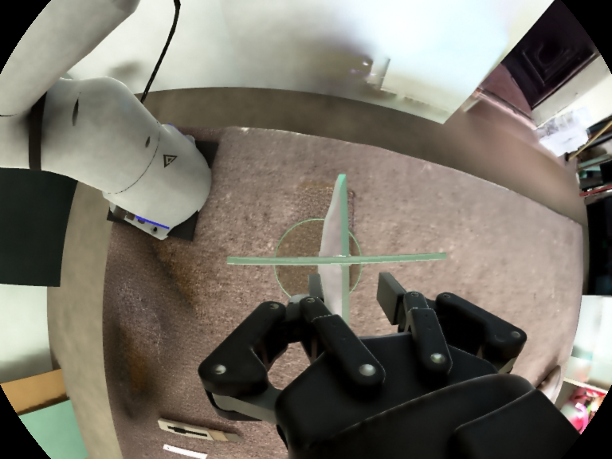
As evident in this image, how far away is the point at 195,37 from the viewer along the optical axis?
85.2 centimetres

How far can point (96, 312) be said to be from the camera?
3.434ft

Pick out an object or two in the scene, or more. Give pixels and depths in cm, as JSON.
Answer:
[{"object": "utility knife", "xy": [179, 425], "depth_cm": 28.2}, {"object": "clear green glass structure", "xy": [341, 248], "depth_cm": 14.8}]

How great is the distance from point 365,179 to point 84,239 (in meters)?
1.788

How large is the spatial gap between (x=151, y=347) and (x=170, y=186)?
28.3cm

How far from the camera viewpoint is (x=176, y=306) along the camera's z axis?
1.079 ft

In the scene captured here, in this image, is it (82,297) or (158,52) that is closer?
(158,52)

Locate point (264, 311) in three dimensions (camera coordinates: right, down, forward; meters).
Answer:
(-0.020, 0.039, 0.108)

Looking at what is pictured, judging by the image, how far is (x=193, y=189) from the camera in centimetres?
31.6

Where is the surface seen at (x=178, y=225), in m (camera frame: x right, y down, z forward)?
(-0.202, -0.007, 0.340)

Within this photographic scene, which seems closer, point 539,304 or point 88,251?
point 539,304

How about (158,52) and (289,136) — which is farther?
(158,52)

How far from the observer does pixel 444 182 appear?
0.372 m

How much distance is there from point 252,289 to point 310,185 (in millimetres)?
182

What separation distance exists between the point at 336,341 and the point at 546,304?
0.645 m

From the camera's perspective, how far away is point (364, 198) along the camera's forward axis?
362 mm

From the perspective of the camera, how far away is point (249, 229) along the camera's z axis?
351 millimetres

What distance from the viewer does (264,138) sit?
374 millimetres
